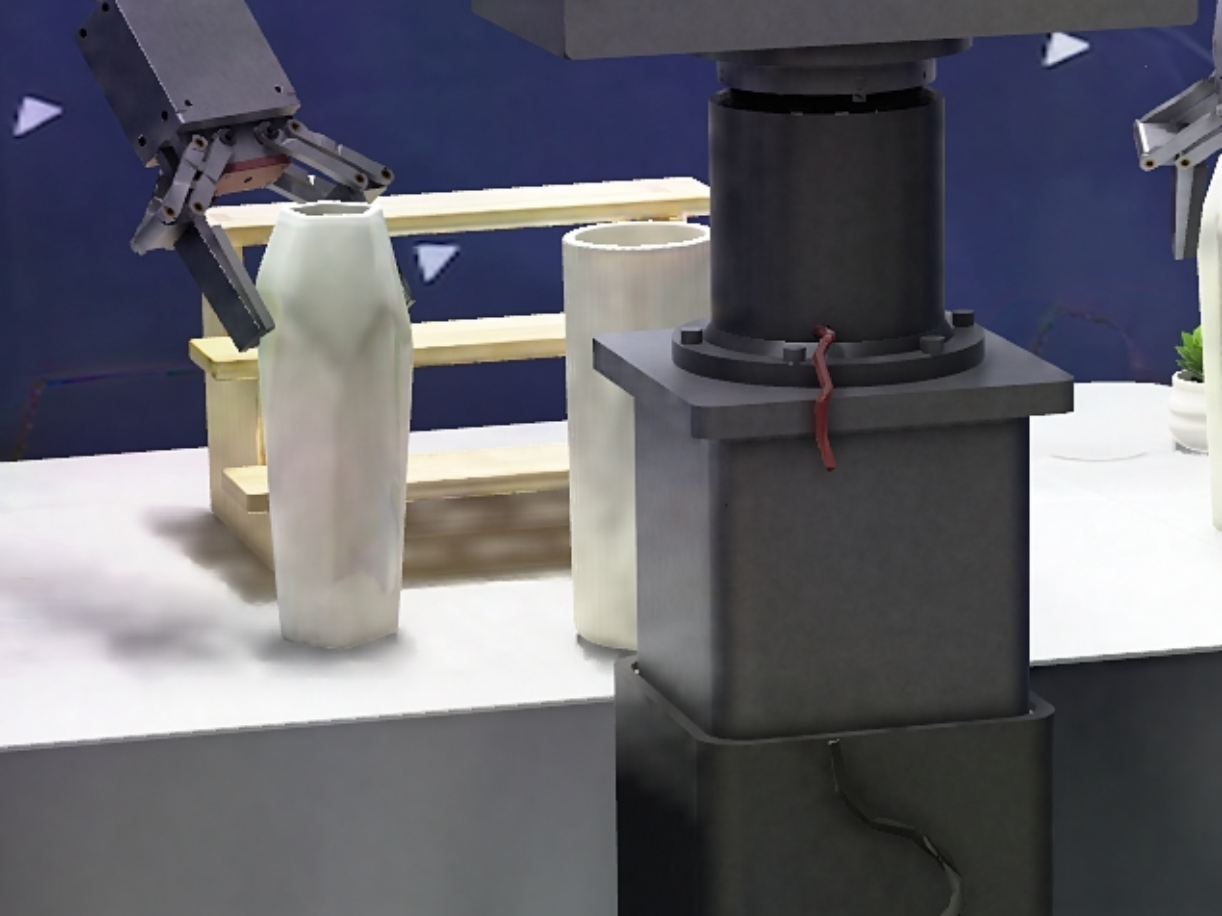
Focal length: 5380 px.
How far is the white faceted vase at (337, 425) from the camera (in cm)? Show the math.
Real size ≈ 22.2 cm
Edge pixels: (332, 202), (343, 648)
Apparent size = sqrt((343 - 332)^2 + (648 - 202)^2) = 446 px
Depth = focal length * real size / apparent size = 5380 * 22.2 / 446 = 267.8 cm
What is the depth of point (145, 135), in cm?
268.6
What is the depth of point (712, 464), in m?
2.25
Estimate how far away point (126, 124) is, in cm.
269.5
